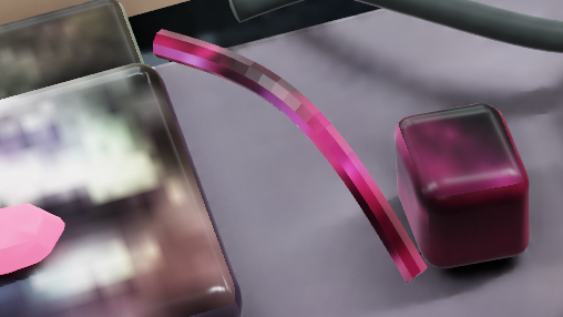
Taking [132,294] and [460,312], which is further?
[460,312]

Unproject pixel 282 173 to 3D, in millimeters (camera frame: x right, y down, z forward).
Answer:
(0, 2, 515)

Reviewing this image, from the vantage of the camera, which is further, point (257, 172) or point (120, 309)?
point (257, 172)

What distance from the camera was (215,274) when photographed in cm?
47.4

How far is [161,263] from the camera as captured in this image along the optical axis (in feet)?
1.56

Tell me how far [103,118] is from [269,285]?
0.04 m

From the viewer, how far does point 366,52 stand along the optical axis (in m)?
0.53

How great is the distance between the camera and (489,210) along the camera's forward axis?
1.621ft

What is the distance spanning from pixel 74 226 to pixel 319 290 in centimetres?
4.2

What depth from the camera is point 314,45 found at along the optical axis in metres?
0.53

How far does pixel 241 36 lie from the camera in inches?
20.85

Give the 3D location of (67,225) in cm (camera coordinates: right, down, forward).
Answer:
(-2.7, 0.8, 47.8)

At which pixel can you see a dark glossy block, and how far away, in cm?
(110,265), 47.5 cm

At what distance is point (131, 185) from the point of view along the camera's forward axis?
0.48 m

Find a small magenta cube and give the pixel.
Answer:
[459,213]

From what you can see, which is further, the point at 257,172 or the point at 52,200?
the point at 257,172

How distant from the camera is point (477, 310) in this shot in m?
0.50
